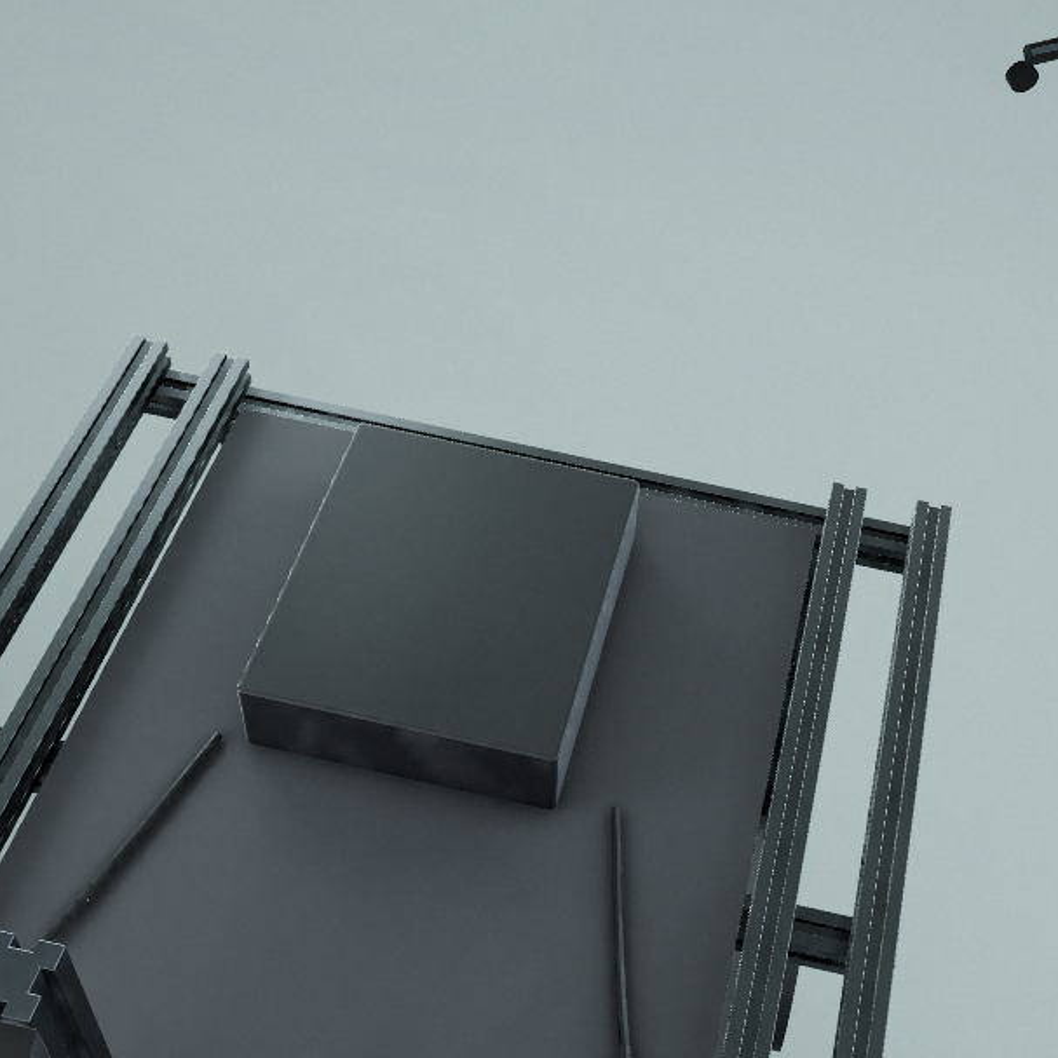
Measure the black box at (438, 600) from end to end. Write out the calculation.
Real size: about 26.8 cm
Endpoints: (399, 777), (472, 446)
Size in pixels = sqrt((472 - 399)^2 + (777 - 446)^2) = 339 px
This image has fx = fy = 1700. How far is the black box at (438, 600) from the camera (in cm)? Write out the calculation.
Depth = focal length * real size / size in pixels = 1700 * 26.8 / 339 = 134.4 cm
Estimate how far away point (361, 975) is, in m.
1.125
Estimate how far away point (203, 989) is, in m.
1.107
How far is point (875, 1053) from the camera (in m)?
1.101
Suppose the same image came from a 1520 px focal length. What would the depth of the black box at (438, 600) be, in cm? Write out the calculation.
Depth = focal length * real size / size in pixels = 1520 * 26.8 / 339 = 120.2 cm
